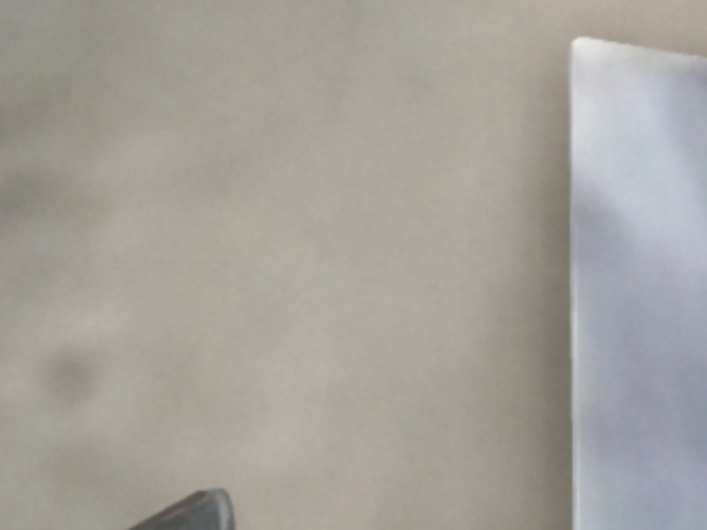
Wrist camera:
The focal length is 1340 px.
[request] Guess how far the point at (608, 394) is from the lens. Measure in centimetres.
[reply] 21.2 cm
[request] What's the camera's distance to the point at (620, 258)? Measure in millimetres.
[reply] 221 mm
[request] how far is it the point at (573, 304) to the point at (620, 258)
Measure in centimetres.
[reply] 1.1 cm
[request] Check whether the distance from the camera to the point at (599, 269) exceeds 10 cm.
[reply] Yes
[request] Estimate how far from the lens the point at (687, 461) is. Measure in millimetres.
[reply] 205 mm
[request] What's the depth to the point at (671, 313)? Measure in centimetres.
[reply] 21.6 cm
